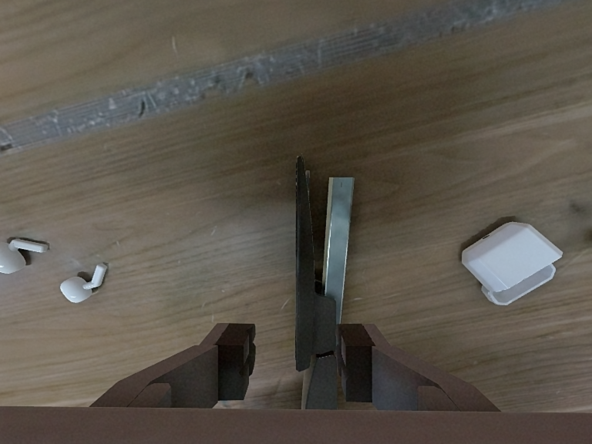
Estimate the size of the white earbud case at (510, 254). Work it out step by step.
True size ≈ 5.7 cm
Edge pixels: (494, 230), (533, 289)
Apparent size = √((533 - 494)² + (289 - 230)²) = 71 px
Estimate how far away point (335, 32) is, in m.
0.14
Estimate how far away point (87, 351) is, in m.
0.19
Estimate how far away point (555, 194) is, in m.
0.16
